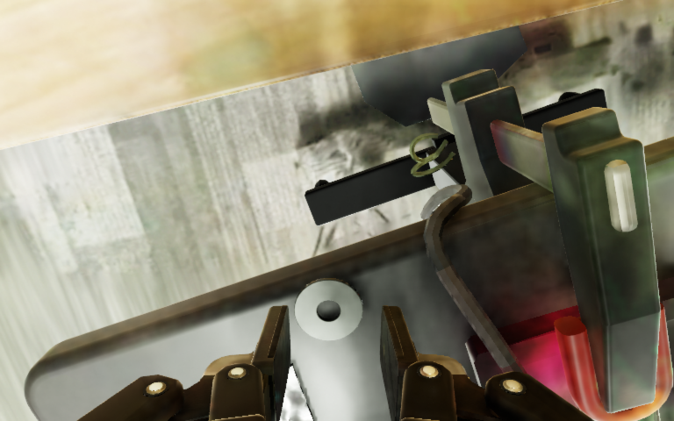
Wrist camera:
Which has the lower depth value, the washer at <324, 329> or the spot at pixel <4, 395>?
the washer at <324, 329>

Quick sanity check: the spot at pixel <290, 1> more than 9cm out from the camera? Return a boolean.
true

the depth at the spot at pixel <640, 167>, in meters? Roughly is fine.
~0.11m

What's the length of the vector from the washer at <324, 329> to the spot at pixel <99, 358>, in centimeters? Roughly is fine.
~9cm

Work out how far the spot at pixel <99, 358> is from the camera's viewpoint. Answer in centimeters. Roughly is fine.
~17cm

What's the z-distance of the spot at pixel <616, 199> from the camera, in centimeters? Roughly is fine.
~11cm

